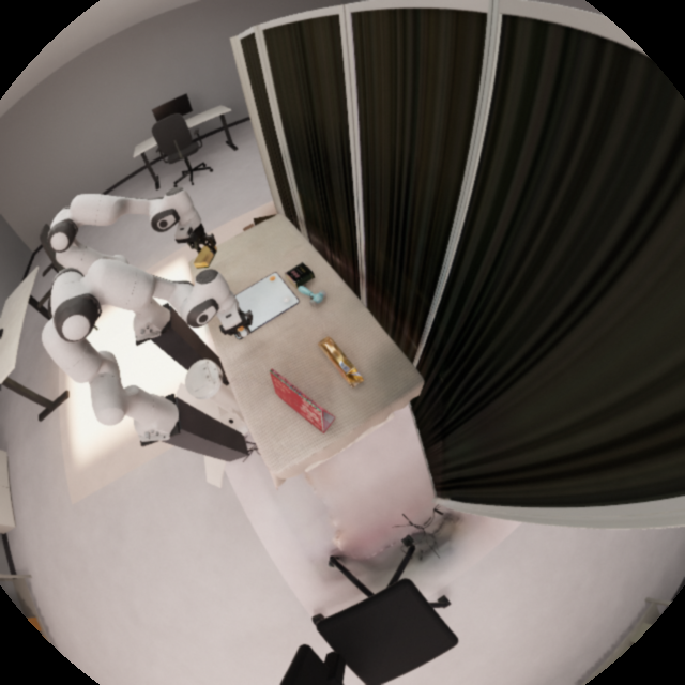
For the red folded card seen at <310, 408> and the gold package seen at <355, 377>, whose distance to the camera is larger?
In terms of distance to the camera, between the red folded card seen at <310, 408> and the gold package seen at <355, 377> the larger belongs to the gold package.
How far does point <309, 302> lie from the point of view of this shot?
Point <309, 302> has a depth from the camera of 44.7 inches.
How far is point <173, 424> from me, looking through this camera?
Point <173, 424> lies at roughly 36.8 inches from the camera.
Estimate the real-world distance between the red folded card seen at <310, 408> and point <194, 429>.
Between the red folded card seen at <310, 408> and point <194, 429>, the distance is 23.4 inches.
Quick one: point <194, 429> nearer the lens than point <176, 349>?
Yep.
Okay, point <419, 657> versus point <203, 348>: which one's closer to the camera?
Weighing point <419, 657> against point <203, 348> for camera distance, the nearer is point <419, 657>.
